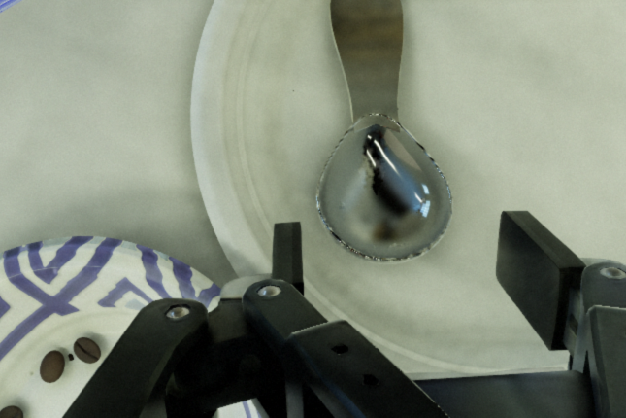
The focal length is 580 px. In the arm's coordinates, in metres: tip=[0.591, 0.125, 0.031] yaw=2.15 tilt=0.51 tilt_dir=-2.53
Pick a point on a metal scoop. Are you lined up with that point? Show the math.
Metal scoop: pixel (388, 197)
Where the gripper would land: (377, 252)
Gap right in the image ≈ 0.007 m
Gap up in the image ≈ 0.022 m
Image right, in the arm's axes = (cos(yaw), sin(yaw)) = (cos(2.15), sin(2.15)) = (-0.547, 0.837)
Image up, in the arm's axes = (-sin(yaw), cos(yaw)) = (-0.837, -0.547)
Move = gap right × image right + gap up × image up = 0.007 × (-0.547, 0.837) + 0.022 × (-0.837, -0.547) = (-0.022, -0.006) m
Goal = tip + move = (0.591, 0.125) + (-0.022, -0.006) = (0.569, 0.119) m
Length of the move = √((-0.022)² + (-0.006)²) = 0.023 m
Lined up (within 0.02 m)? 0.023 ≥ 0.02, so no
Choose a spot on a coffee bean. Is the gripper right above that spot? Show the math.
Coffee bean: pixel (82, 352)
Where the gripper would land: (377, 252)
Gap right in the image ≈ -0.110 m
Gap up in the image ≈ -0.030 m
Image right, in the arm's axes = (cos(yaw), sin(yaw)) = (cos(2.15), sin(2.15)) = (-0.547, 0.837)
Image up, in the arm's axes = (-sin(yaw), cos(yaw)) = (-0.837, -0.547)
Move = gap right × image right + gap up × image up = -0.110 × (-0.547, 0.837) + (-0.030) × (-0.837, -0.547) = (0.085, -0.076) m
Goal = tip + move = (0.591, 0.125) + (0.085, -0.076) = (0.676, 0.049) m
Length of the move = √(0.085² + (-0.076)²) = 0.114 m
Lined up (within 0.02 m)? 0.114 ≥ 0.02, so no
